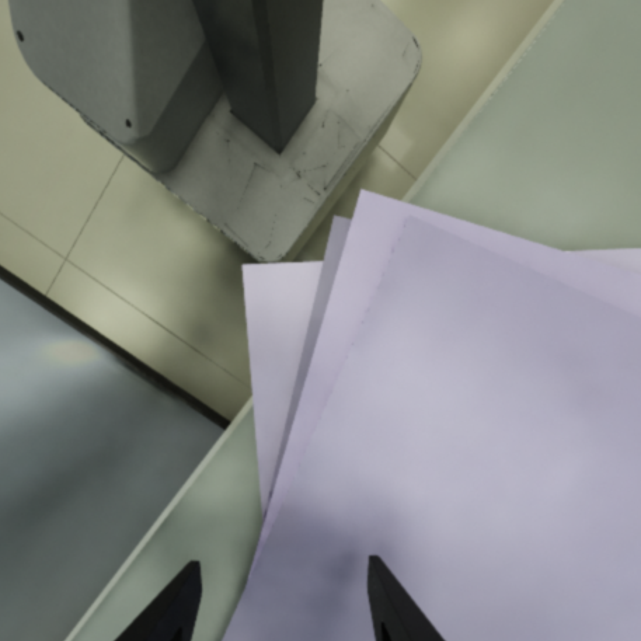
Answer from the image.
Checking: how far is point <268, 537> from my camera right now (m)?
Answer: The depth is 0.087 m.
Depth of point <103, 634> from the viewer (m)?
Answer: I'd estimate 0.090 m.
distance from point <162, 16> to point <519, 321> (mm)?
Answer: Around 575 mm.
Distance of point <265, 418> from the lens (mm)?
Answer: Roughly 88 mm.
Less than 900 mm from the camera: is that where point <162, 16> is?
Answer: yes
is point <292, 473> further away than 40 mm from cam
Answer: yes
